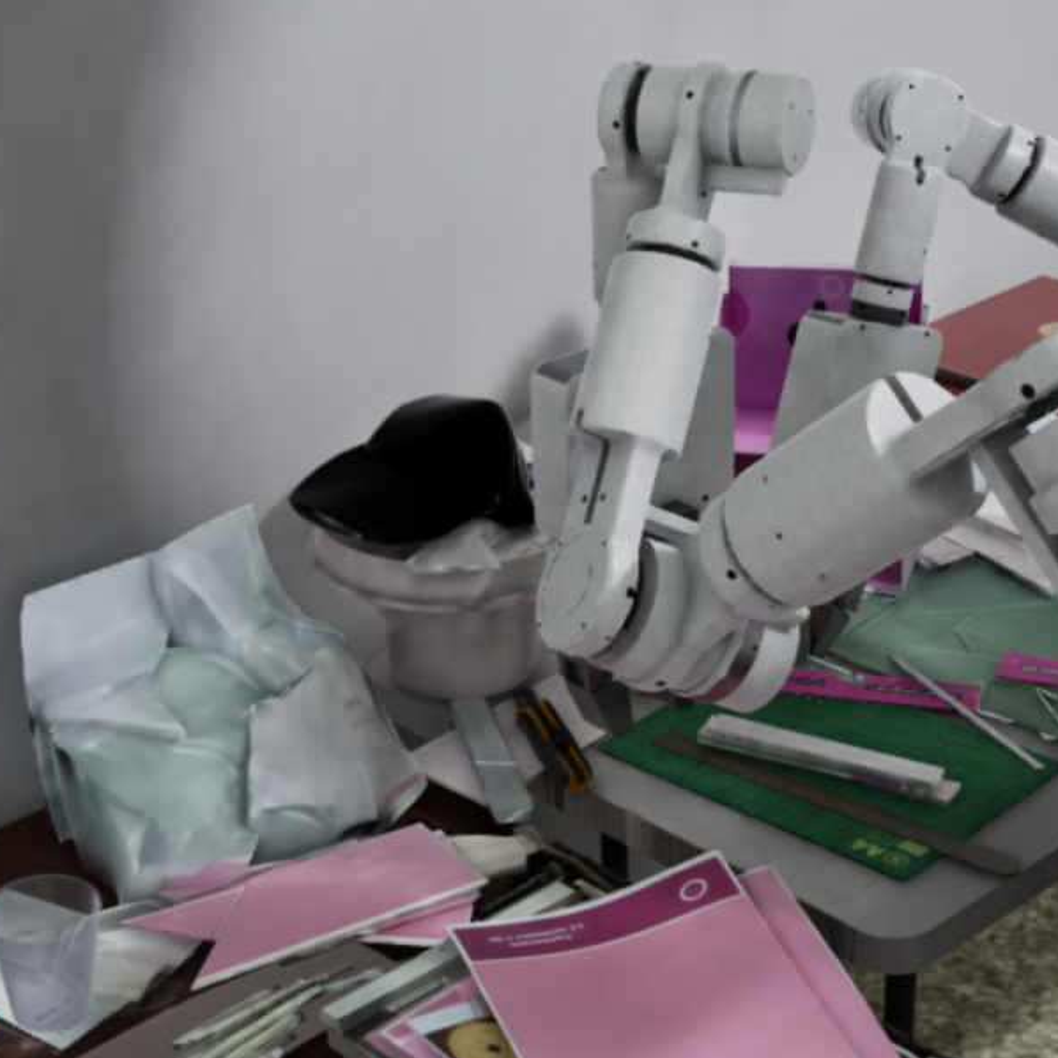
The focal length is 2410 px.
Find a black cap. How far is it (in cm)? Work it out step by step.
Pixel: (482, 476)
Endpoints: (291, 490), (523, 453)
Span in the image = sqrt((523 - 291)**2 + (490 - 453)**2) = 235 px
Real span ~ 19.5 cm
Depth = focal length * real span / span in the image = 2410 * 19.5 / 235 = 200.0 cm
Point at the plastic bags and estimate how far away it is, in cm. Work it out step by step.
Pixel: (214, 751)
Endpoints: (49, 816), (355, 651)
Span in the image = sqrt((355 - 49)**2 + (816 - 651)**2) = 348 px
Real span ~ 28.4 cm
Depth = focal length * real span / span in the image = 2410 * 28.4 / 348 = 196.7 cm
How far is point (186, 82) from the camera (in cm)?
195.2
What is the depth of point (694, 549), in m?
1.516
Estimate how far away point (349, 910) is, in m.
1.802
